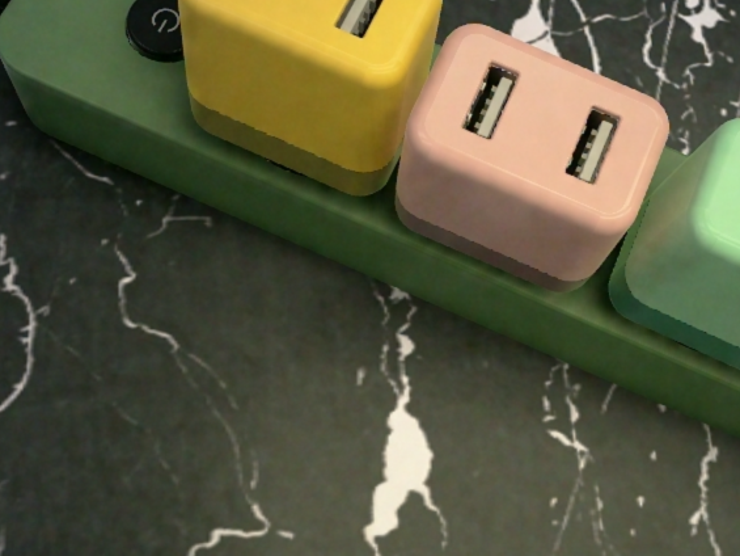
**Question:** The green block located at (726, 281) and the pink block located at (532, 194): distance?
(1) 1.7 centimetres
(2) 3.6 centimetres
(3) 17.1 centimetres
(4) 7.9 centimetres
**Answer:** (2) 3.6 centimetres

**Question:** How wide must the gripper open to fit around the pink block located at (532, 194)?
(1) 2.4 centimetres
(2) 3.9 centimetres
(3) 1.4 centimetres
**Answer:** (2) 3.9 centimetres

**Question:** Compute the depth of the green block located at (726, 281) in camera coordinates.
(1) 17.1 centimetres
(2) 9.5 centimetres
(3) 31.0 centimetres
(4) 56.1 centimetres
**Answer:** (1) 17.1 centimetres

